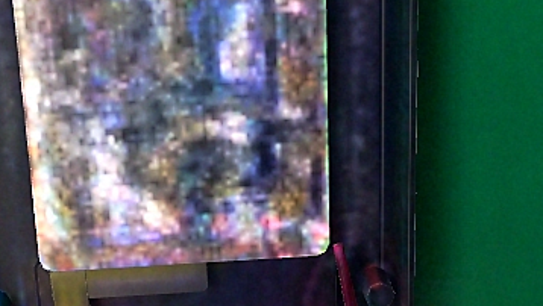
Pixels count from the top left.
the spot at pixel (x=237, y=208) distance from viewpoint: 5.0 in
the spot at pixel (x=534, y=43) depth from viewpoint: 5.3 in
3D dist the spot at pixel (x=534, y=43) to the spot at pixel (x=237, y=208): 1.6 in
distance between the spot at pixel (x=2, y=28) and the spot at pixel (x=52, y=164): 0.7 in
